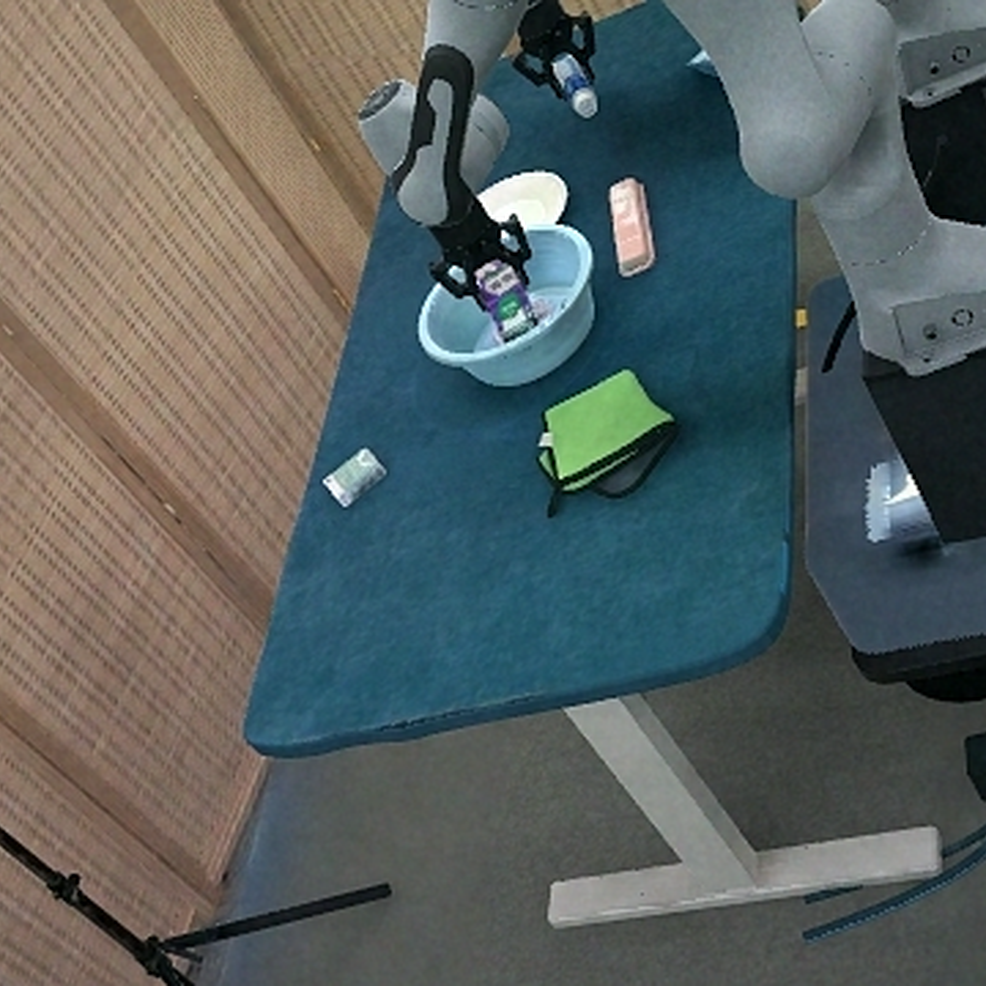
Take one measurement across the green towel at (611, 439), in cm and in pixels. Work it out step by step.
Real span ≈ 17.0 cm
Endpoints: (545, 474), (665, 412)
Span in the image = √((665 - 545)² + (474 - 412)²) = 135 px
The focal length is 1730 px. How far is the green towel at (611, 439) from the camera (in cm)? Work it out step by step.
Depth = focal length · real span / span in the image = 1730 · 17.0 / 135 = 217.9 cm
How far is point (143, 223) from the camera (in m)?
2.876
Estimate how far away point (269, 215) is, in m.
3.037
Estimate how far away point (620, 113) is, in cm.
262.5
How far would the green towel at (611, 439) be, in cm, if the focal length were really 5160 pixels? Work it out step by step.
Depth = focal length · real span / span in the image = 5160 · 17.0 / 135 = 649.8 cm
